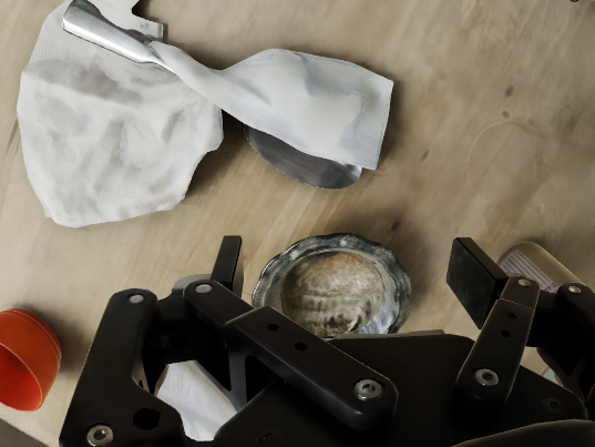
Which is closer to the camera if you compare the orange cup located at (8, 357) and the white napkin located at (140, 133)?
the white napkin
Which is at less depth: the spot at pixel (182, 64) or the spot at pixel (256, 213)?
the spot at pixel (182, 64)
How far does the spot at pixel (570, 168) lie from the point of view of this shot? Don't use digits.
two hundred twenty-two millimetres
